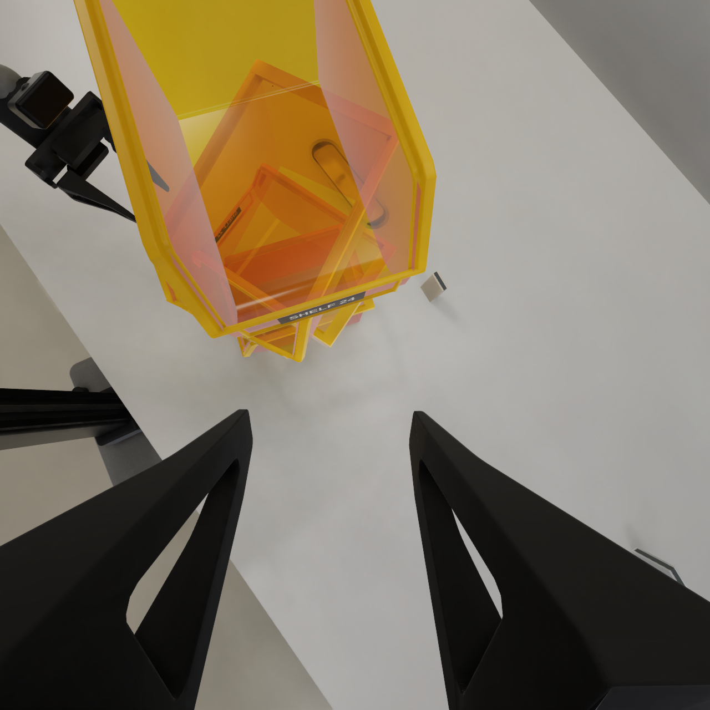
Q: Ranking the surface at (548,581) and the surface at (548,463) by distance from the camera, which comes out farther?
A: The surface at (548,463).
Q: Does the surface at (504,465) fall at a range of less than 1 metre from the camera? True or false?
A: True.
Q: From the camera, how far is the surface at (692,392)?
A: ~0.700 metres.
